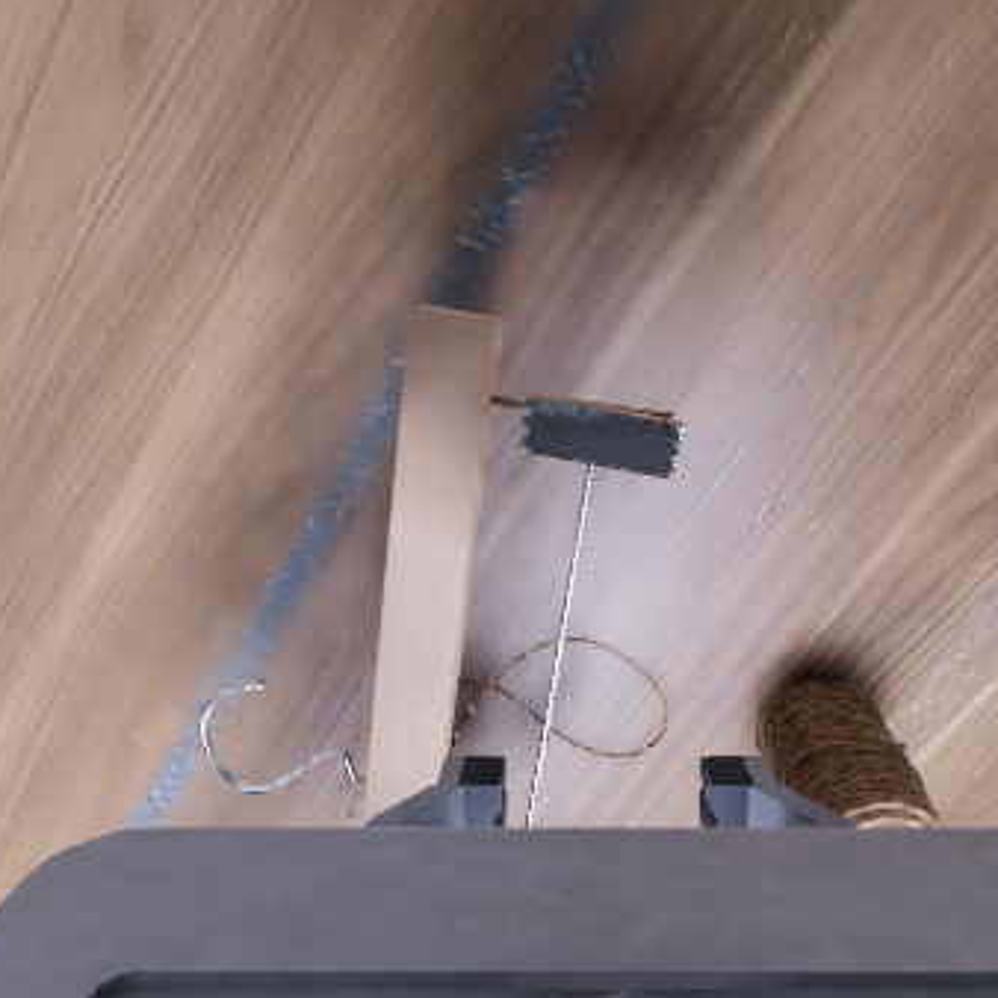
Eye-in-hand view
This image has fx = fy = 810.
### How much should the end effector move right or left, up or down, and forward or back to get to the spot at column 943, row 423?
The fingertips need to go 17.9cm right, 7.5cm up and 22.0cm forward.

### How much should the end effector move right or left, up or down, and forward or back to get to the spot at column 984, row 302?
The fingertips need to go 19.0cm right, 13.4cm up and 21.0cm forward.

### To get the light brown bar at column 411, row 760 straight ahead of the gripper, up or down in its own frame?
For pointing at the light brown bar at column 411, row 760, the required vertical shift in the gripper's own frame is down.

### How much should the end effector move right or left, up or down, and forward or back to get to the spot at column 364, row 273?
The fingertips need to go 10.7cm left, 14.7cm up and 21.0cm forward.

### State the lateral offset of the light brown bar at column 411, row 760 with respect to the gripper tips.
Looks like 6.6cm left.

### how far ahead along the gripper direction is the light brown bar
9.0cm forward.

